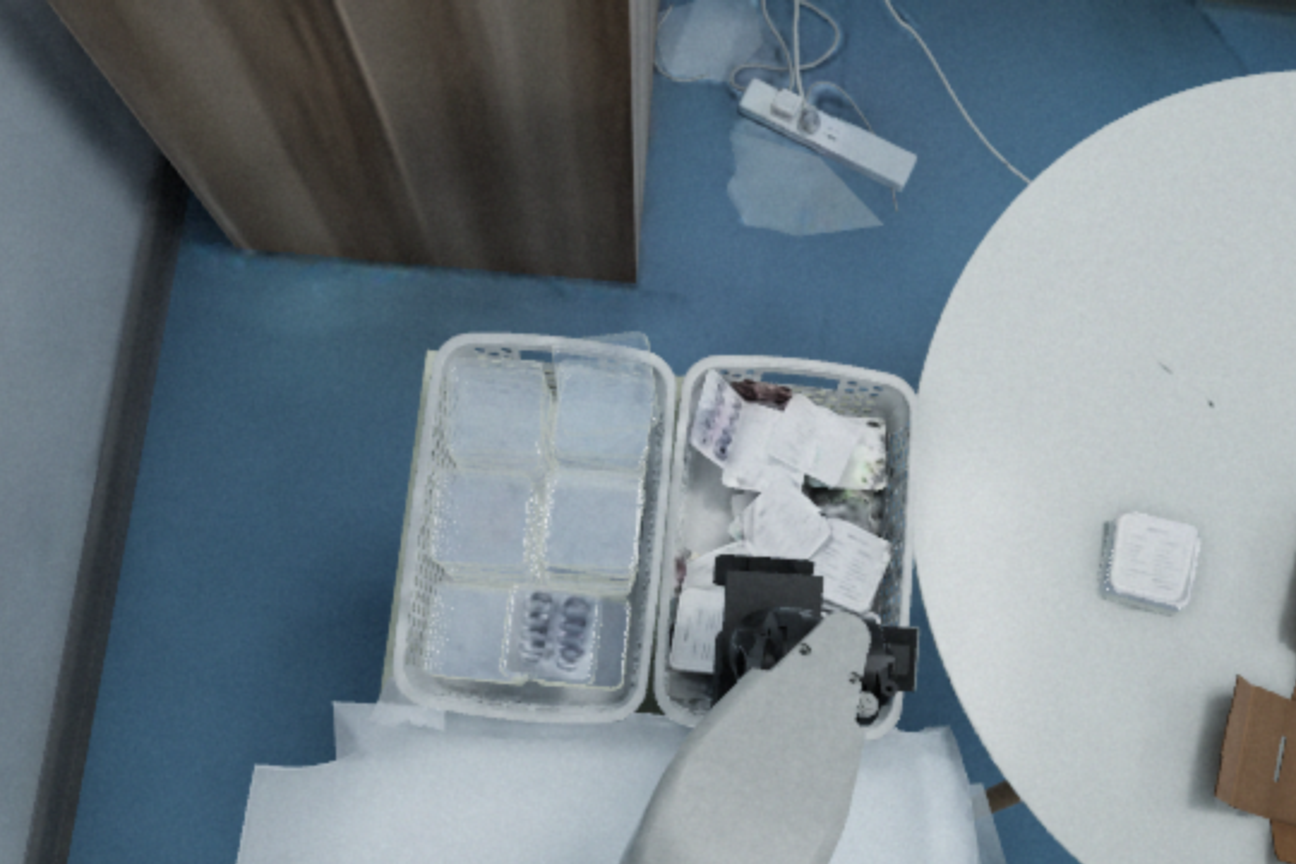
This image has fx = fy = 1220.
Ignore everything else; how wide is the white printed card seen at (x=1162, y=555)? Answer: I'd say 6.5 cm.
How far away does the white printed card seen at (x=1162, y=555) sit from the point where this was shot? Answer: Somewhere near 98.1 cm.
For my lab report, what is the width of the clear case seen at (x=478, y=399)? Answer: Probably around 7.3 cm.
